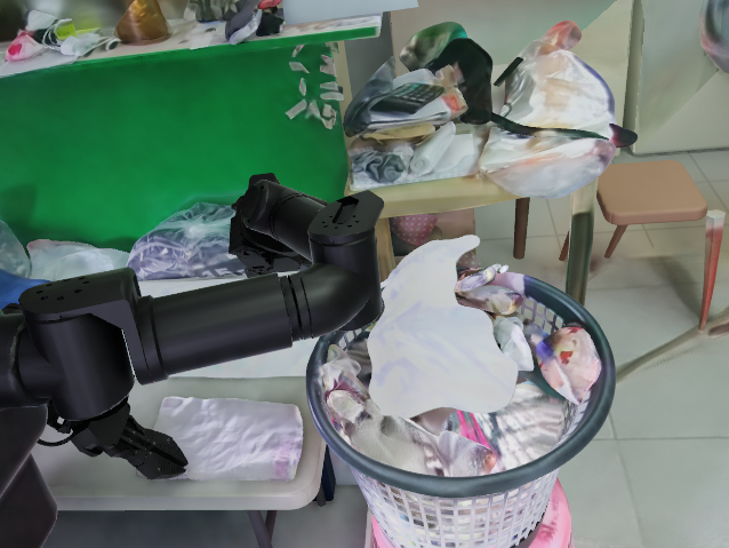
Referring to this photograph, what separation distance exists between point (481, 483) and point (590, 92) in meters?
1.129

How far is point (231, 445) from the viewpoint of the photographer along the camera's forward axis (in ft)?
3.985

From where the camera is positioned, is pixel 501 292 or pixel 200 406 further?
pixel 200 406

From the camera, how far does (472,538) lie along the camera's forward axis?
101.2 centimetres

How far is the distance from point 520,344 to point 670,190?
1.135 metres

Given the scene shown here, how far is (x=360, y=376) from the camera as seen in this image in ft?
3.725

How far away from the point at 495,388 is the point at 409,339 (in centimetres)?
14.3

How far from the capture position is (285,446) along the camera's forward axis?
119.7cm

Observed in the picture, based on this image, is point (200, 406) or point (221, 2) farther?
point (221, 2)

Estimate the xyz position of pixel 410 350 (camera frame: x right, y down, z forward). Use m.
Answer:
(0.066, 0.110, 1.014)

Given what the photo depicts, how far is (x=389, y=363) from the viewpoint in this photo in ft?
3.388

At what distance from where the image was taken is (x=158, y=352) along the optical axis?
71.2 centimetres

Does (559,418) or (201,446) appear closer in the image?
(559,418)

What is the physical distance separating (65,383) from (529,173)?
3.434ft

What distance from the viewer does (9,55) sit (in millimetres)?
1499

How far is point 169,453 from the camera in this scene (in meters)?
1.141

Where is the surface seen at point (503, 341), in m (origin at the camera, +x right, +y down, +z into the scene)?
(0.210, 0.101, 1.069)
